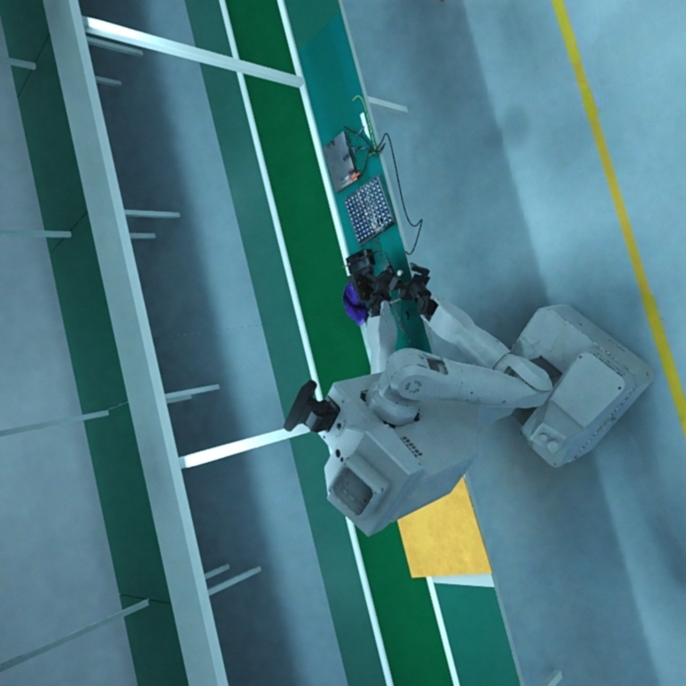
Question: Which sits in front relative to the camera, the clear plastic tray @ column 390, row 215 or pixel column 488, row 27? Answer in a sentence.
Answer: Depth-wise, of the clear plastic tray @ column 390, row 215 and pixel column 488, row 27, the nearer is the clear plastic tray @ column 390, row 215.

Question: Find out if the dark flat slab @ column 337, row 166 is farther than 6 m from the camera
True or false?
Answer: False.

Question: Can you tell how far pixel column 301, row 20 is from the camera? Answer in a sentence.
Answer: Judging by eye, pixel column 301, row 20 is 2.59 m from the camera.

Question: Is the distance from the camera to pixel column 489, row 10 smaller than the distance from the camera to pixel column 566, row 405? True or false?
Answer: False.

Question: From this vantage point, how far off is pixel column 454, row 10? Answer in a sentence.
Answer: The camera is separated from pixel column 454, row 10 by 2.87 m.

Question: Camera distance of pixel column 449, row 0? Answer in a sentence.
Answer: The estimated depth of pixel column 449, row 0 from the camera is 2.88 m.

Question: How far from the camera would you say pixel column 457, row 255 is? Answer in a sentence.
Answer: In camera coordinates, pixel column 457, row 255 has a depth of 3.01 m.

